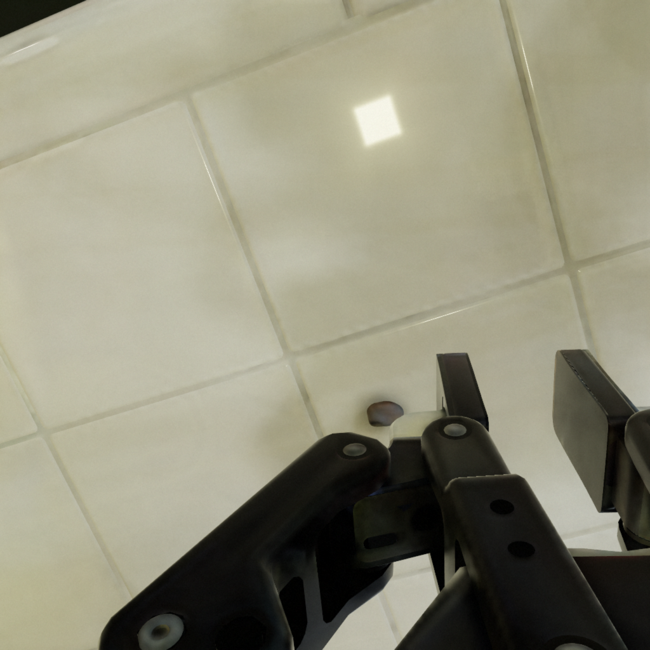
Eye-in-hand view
**Question:** How far is the point at (x=146, y=615) from me, looking through this camera?
**Answer:** 83 mm

**Question:** Estimate the camera's range to the point at (x=615, y=340).
**Answer:** 256 mm

**Question:** Check if the point at (x=579, y=39) is closer to camera than the point at (x=305, y=643). (yes/no)
**Answer:** no

**Question:** How far does the point at (x=517, y=343) lie from the point of view of this shot?
**Answer:** 259 mm

